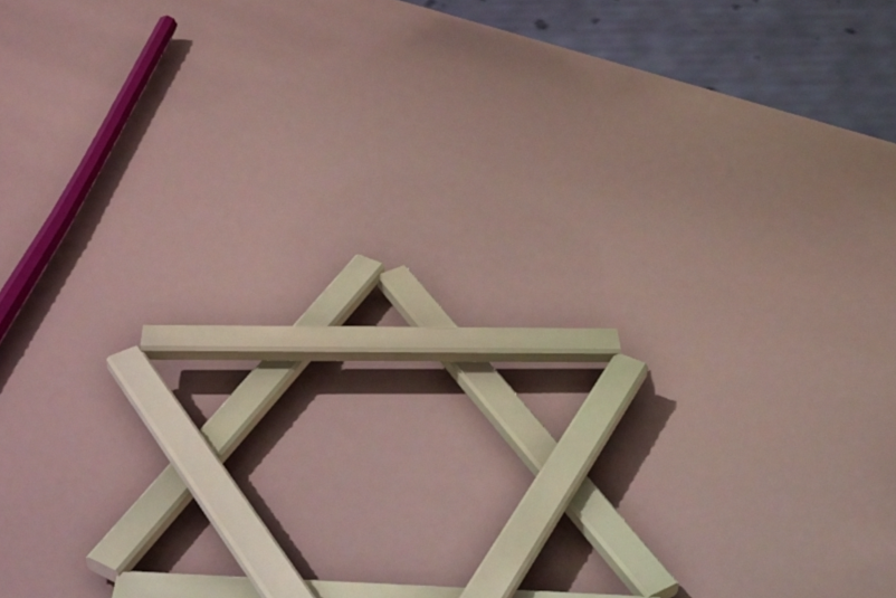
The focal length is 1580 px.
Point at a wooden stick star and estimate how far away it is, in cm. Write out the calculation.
Position in the image: (220, 594)
Edge pixels: (157, 477), (629, 526)
Apparent size = √((629 - 157)² + (526 - 477)²) = 475 px
True size ≈ 5.8 cm
Distance = focal length · true size / apparent size = 1580 · 5.8 / 475 = 19.3 cm
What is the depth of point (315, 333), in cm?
20.8
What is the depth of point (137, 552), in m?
0.187
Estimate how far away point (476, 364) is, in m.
0.211
